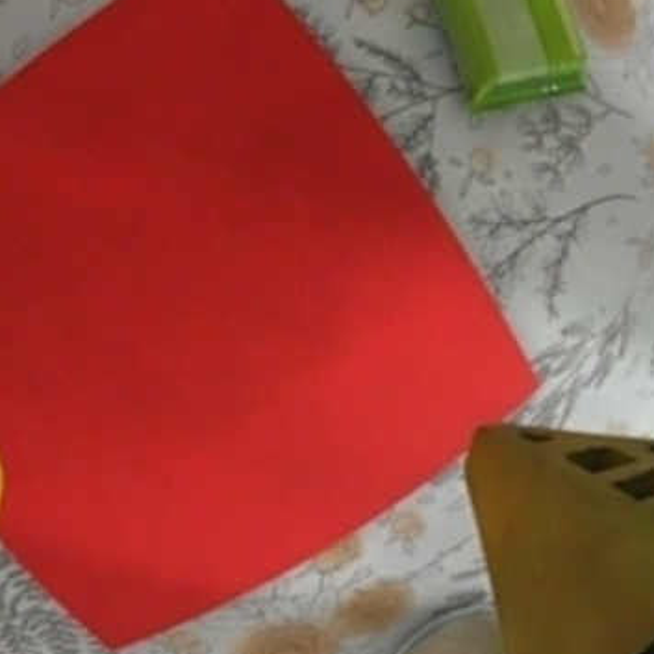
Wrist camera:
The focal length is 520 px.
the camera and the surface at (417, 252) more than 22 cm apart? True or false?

false

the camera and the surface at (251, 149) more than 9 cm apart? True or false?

true

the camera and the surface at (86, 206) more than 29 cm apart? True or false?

false

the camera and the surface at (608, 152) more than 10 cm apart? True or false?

true

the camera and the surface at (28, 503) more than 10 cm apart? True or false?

true

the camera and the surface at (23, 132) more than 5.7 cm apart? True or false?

true

